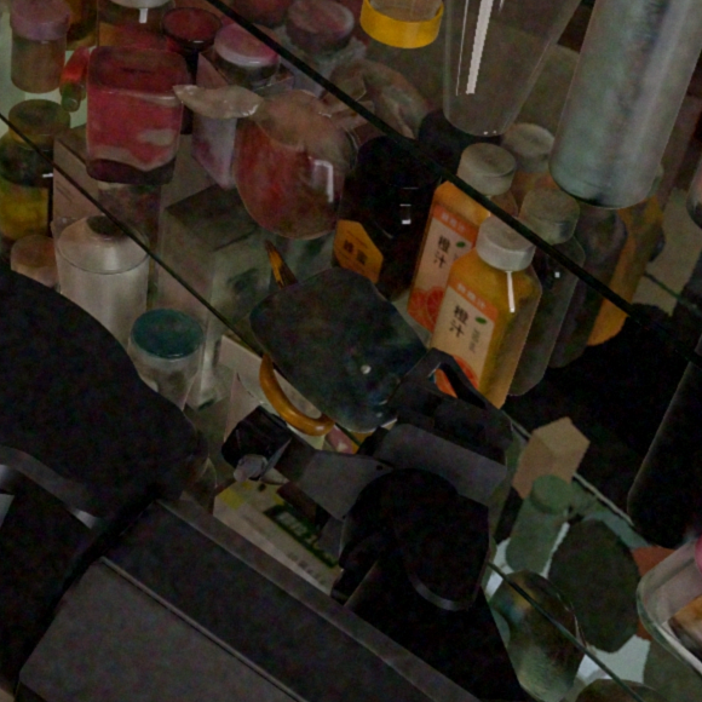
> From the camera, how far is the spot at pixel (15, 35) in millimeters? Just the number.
1206
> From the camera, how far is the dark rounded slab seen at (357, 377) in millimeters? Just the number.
988
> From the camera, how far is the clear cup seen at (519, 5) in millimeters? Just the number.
762
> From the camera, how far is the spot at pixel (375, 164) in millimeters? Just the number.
1046
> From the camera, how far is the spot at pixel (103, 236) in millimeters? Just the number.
1246
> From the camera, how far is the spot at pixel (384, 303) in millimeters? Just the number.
1038
